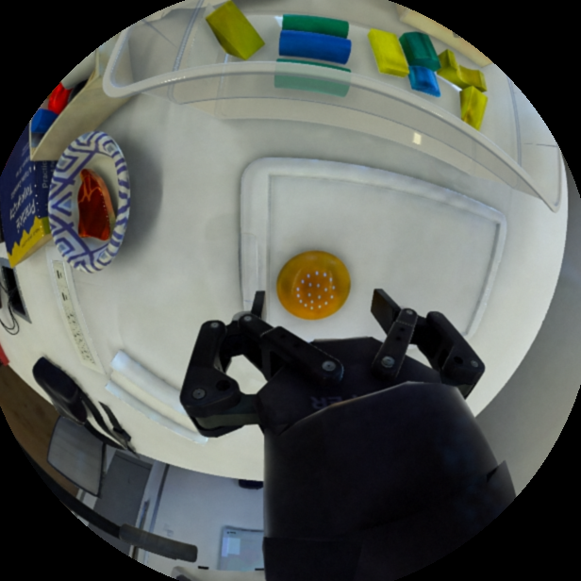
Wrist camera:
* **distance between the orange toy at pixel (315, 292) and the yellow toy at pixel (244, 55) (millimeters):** 238
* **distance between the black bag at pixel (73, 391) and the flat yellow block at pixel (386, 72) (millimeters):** 763
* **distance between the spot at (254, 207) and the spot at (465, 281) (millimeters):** 264
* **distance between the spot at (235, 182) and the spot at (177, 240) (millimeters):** 79
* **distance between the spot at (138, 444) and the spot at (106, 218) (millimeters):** 651
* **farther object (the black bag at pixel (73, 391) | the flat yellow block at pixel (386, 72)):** black bag
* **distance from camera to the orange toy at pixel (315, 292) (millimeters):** 185
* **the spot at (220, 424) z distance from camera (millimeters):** 71
